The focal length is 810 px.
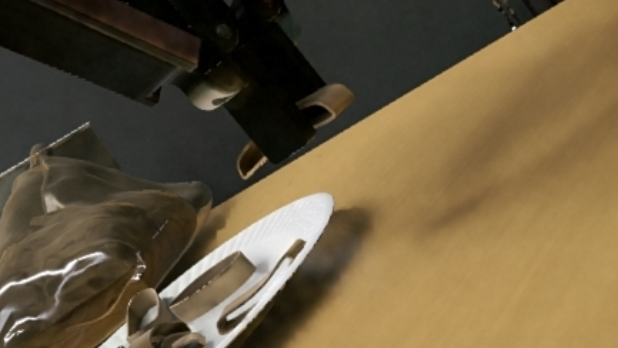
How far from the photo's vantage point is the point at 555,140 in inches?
11.10

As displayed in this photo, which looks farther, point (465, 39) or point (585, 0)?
point (465, 39)

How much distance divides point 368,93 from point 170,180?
1.315 ft

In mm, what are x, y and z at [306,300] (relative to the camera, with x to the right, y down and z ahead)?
(-1, 51, 329)

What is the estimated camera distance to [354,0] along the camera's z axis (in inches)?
26.93

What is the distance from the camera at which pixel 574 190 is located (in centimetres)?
23.1

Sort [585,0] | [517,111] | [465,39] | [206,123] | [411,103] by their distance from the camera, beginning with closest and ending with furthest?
[517,111]
[585,0]
[411,103]
[465,39]
[206,123]

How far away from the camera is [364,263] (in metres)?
0.316

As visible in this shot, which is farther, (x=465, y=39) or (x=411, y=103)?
(x=465, y=39)

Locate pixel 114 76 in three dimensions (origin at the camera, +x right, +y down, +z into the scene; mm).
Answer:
(-59, -30, 247)

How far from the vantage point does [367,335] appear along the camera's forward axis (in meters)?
0.246

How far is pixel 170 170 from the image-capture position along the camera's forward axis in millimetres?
1038

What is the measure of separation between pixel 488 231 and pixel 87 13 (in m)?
0.135

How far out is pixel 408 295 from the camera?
251 millimetres

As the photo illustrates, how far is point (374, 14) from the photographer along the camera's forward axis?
680 mm

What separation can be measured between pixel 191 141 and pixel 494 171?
701 millimetres

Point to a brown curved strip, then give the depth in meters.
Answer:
(341, 97), 0.264 meters

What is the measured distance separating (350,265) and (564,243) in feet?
0.434
